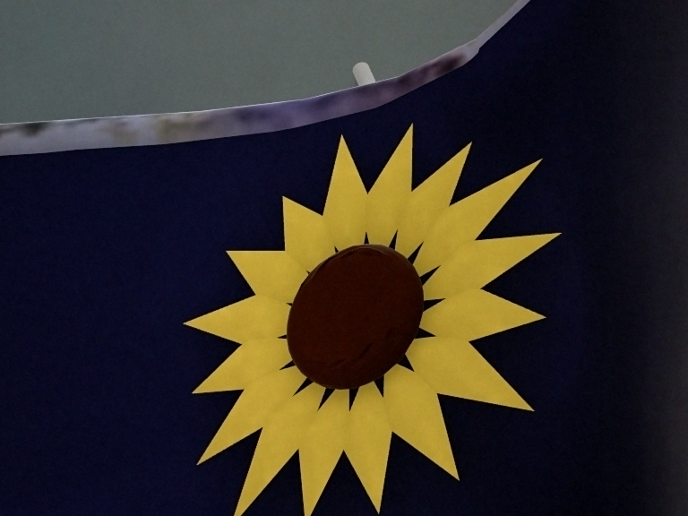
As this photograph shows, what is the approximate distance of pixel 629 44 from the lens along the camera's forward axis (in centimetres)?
34.5

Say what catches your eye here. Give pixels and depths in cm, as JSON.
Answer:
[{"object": "yellow sunflower", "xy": [338, 314], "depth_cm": 36.2}]

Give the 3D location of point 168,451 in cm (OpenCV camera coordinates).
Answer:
(-4.2, 4.6, 39.2)

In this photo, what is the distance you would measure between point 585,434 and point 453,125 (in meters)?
0.10

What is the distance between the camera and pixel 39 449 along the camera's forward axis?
405 mm

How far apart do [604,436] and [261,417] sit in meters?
0.09

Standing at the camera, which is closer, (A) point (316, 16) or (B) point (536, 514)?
(B) point (536, 514)

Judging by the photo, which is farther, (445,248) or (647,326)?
(445,248)

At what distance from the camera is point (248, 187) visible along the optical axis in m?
0.42

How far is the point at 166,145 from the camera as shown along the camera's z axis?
429mm

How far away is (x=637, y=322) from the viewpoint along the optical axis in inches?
12.15

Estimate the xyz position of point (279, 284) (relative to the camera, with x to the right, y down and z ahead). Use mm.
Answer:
(-15, 6, 384)

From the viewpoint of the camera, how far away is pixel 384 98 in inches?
16.16

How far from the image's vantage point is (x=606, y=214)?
0.34 metres

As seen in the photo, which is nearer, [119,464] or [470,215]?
[470,215]

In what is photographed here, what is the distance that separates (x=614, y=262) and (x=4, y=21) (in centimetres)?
100.3

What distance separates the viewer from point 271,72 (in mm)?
1153

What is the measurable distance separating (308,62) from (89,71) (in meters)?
0.17
